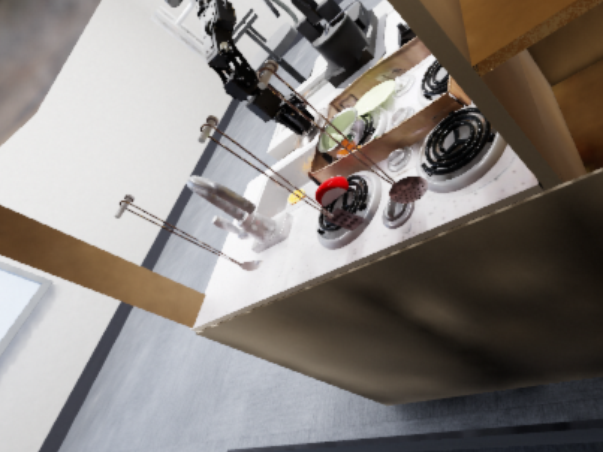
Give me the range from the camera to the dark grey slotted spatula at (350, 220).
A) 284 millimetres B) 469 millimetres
B)
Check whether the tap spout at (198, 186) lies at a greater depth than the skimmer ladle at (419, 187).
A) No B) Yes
B)
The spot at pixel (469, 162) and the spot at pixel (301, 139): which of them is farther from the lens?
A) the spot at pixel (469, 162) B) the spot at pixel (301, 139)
B)
